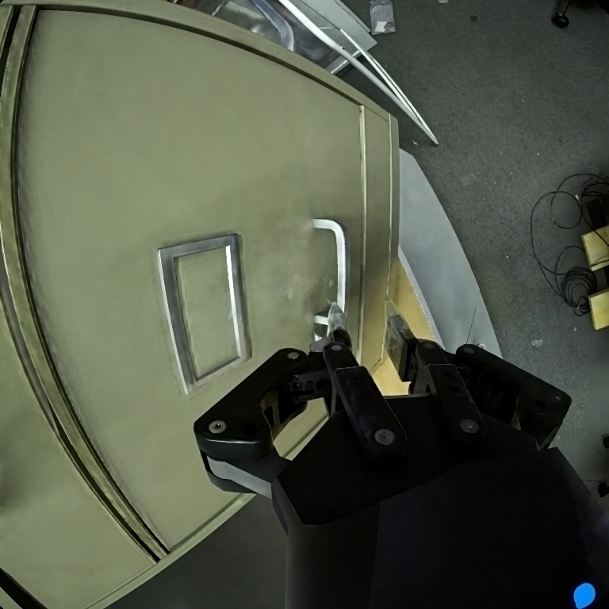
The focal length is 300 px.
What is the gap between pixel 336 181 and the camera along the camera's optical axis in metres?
0.26

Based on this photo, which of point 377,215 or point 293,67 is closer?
point 293,67

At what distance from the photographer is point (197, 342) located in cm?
16.7

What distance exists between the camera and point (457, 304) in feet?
2.27

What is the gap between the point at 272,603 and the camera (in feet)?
1.06

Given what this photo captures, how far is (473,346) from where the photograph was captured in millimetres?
120

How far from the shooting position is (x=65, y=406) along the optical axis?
0.331 feet

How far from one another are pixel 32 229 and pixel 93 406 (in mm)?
89

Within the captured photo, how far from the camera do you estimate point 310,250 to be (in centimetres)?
24.6

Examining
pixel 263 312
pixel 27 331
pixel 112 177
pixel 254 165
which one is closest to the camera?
pixel 27 331

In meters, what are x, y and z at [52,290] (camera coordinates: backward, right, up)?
(-0.094, -0.108, 0.006)

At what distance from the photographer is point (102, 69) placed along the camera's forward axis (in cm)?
8.2

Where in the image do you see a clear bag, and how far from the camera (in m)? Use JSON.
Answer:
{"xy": [378, 14], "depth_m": 0.930}

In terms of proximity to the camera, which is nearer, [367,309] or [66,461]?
[66,461]

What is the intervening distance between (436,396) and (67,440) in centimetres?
42.3

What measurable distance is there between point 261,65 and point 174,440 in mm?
258

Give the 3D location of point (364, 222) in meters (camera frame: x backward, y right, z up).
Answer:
(-0.318, 0.067, 0.092)

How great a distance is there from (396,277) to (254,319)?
294 mm
